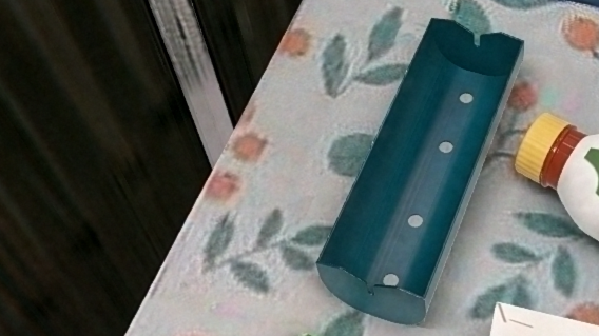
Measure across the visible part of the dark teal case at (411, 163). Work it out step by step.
True size ≈ 6.0 cm
Endpoints: (370, 148), (474, 188)
Apparent size = sqrt((474 - 370)^2 + (188 - 148)^2) = 111 px
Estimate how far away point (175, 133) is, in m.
1.112
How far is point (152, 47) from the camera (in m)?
1.007
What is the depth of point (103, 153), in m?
1.028
